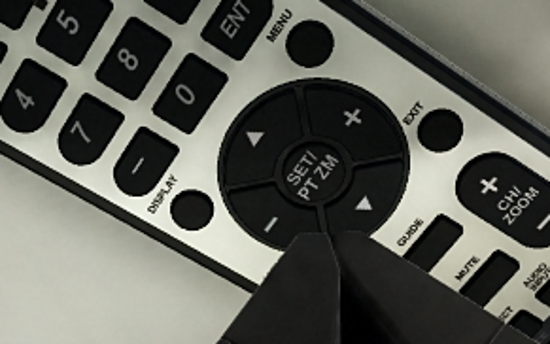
Does the point at x=397, y=76 or the point at x=67, y=337 sit farther from the camera?
=> The point at x=67, y=337, it's more distant.
The point at x=288, y=265 is how far from the point at x=275, y=335? (Unit: centimetres) Round it.
=> My estimate is 2 cm.
Work out whether the point at x=384, y=172 or the point at x=288, y=265 is the more distant one.
=> I think the point at x=384, y=172.
